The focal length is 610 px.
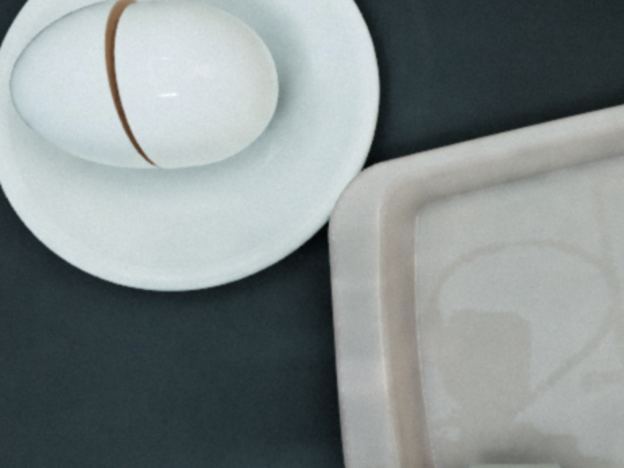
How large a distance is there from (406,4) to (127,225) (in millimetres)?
94

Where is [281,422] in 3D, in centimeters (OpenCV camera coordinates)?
(-0.6, 4.7, 16.1)

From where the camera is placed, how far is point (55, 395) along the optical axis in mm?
175

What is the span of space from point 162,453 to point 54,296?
0.162ft

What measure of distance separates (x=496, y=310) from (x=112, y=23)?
0.109 m

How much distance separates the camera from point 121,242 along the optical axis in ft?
0.550

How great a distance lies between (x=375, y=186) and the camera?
14.9 cm

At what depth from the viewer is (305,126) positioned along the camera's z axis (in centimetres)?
16.5

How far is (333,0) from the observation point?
16.1 centimetres

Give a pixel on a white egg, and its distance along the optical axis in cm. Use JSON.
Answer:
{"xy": [171, 49], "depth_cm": 13.4}

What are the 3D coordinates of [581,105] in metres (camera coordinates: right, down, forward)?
(0.073, -0.035, 0.151)

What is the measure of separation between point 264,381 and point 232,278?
2.8cm

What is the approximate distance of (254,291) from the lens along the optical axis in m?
0.166

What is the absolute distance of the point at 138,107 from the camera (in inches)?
5.39

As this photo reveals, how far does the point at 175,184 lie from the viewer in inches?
6.75
